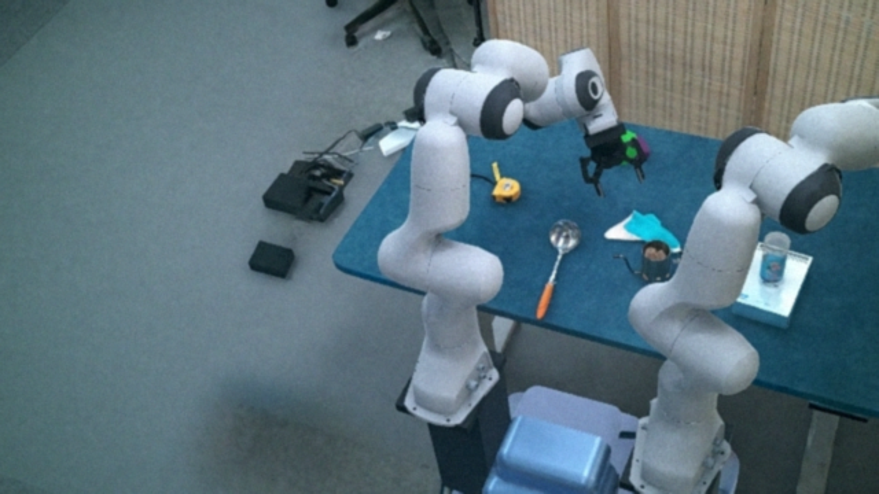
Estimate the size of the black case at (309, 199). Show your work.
True span ≈ 27.8 cm
Opposite edges: (268, 188), (337, 207)
Span in the image = sqrt((337 - 268)^2 + (207 - 188)^2) = 72 px
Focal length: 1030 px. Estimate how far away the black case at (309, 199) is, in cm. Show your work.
Depth = focal length * true span / span in the image = 1030 * 27.8 / 72 = 397.7 cm
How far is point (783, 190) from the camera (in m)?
1.59
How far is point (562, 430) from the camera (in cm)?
209.5
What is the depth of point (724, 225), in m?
1.62
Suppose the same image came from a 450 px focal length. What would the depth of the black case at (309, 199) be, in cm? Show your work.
Depth = focal length * true span / span in the image = 450 * 27.8 / 72 = 173.8 cm
